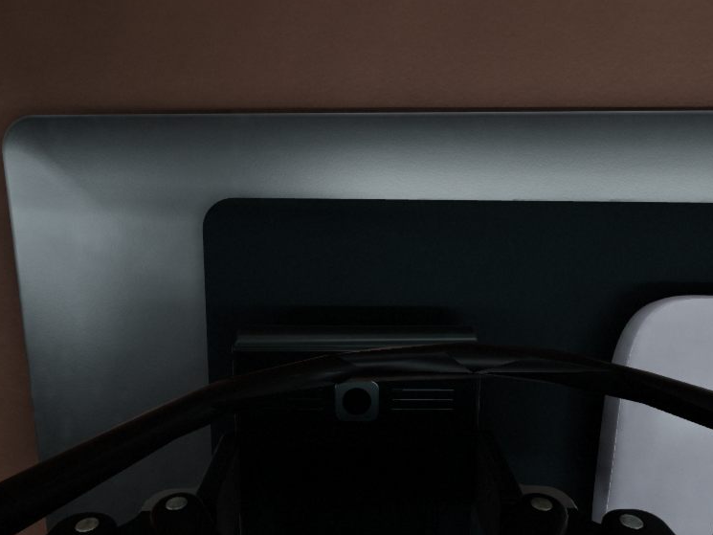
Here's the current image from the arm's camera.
Prompt: Along the viewing direction, how far away is the surface at 485,533 in inches?
Response: About 6.3 inches from the camera.

Prompt: Distance of the surface at 255,433 from the lens in inches?
Response: Roughly 6.7 inches from the viewpoint.

Prompt: How much distance separates the camera from the surface at 359,1 in inches?
Response: It's roughly 7.4 inches from the lens.

Prompt: Depth ordering question: the surface at 645,512 in front of the surface at 237,425 relative to the camera?
Response: Yes.

